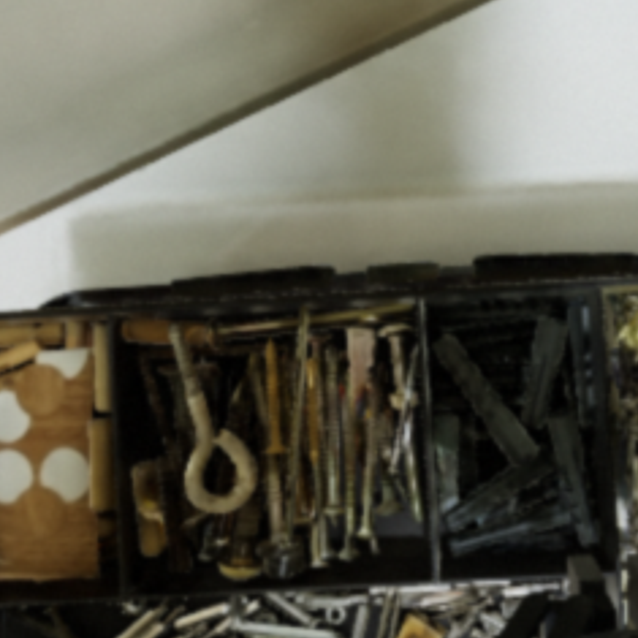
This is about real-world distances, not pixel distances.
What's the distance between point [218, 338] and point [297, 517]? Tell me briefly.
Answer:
That's roughly 6.3 centimeters.
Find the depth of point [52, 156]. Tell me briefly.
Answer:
The depth is 41.3 centimeters.
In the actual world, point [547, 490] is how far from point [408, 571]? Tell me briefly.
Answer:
They're about 5.3 centimeters apart.
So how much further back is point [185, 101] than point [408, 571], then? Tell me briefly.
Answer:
The gap is 18.8 centimeters.
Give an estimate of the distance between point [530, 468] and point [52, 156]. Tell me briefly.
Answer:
Roughly 31.9 centimeters.
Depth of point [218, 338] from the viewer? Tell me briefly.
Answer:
That's 23.1 centimeters.
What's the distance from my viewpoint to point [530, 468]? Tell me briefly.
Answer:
Roughly 21.8 centimeters from the viewpoint.
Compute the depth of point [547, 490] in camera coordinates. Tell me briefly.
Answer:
About 22.1 centimeters from the camera.
